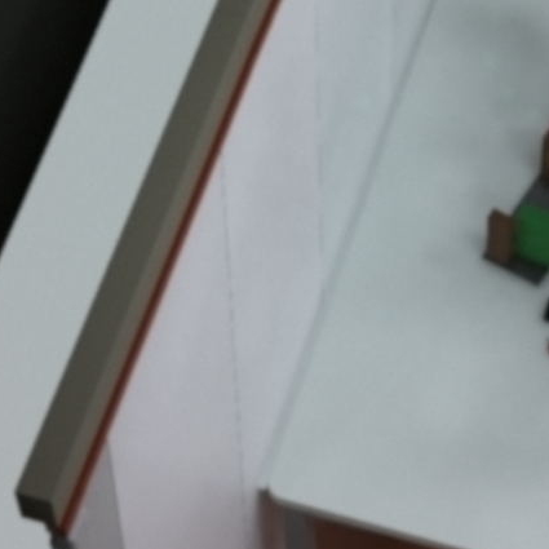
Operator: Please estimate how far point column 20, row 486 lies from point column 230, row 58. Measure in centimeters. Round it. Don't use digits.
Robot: Sixty-three centimetres.
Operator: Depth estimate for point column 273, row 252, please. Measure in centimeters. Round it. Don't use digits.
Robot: Three hundred eighty-eight centimetres.
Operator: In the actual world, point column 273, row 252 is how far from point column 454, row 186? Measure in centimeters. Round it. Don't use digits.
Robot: Seventy-two centimetres.
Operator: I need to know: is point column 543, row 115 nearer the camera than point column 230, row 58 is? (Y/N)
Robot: N.
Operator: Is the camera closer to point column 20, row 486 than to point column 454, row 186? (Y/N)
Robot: Y.
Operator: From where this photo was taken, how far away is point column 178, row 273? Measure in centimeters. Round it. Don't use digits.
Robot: Three hundred thirty-one centimetres.
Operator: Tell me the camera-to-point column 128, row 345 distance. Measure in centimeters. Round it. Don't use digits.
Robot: Three hundred seventeen centimetres.
